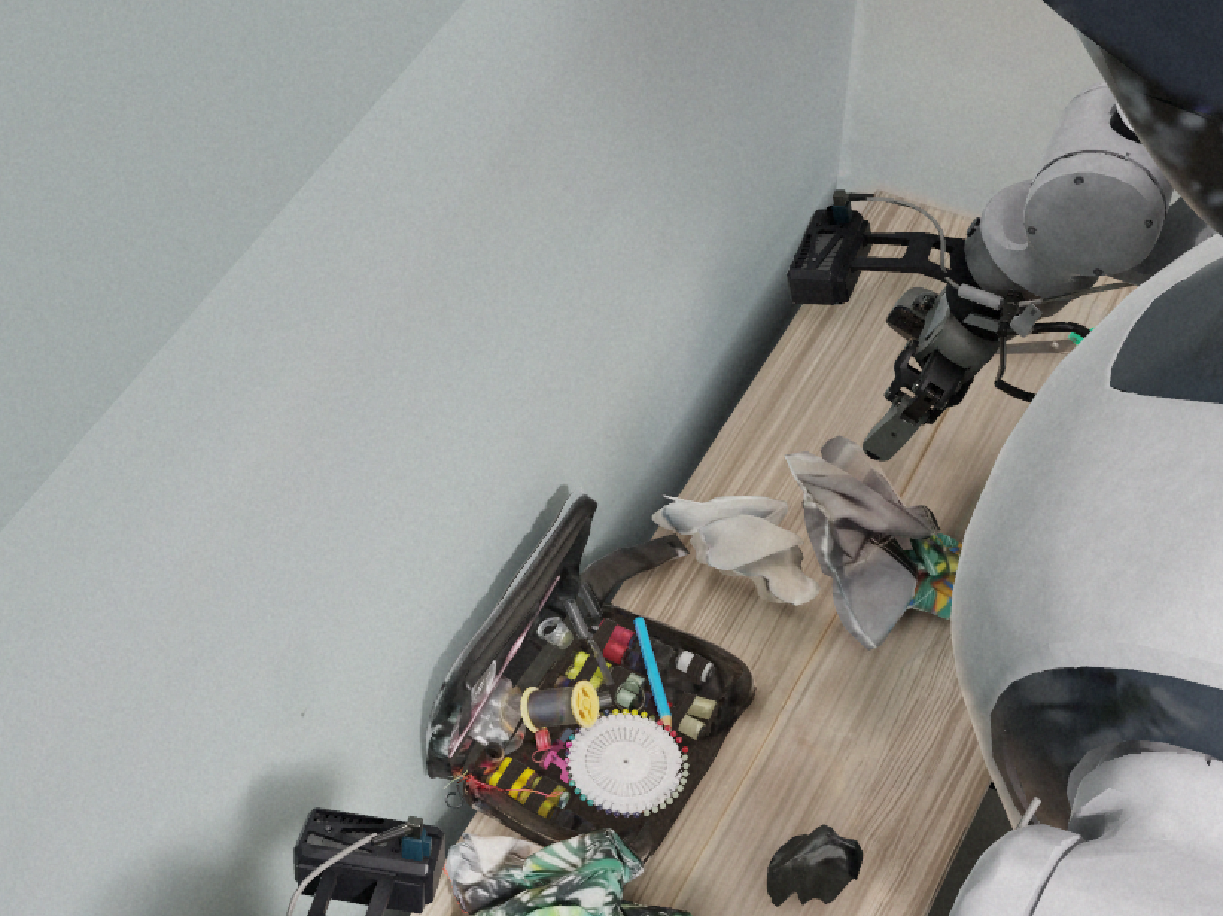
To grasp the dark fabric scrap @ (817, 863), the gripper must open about 0.06 meters.
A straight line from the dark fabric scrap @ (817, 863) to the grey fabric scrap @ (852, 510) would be 0.28 meters long.
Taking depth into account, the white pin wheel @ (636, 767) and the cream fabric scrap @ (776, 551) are 0.22 meters apart.
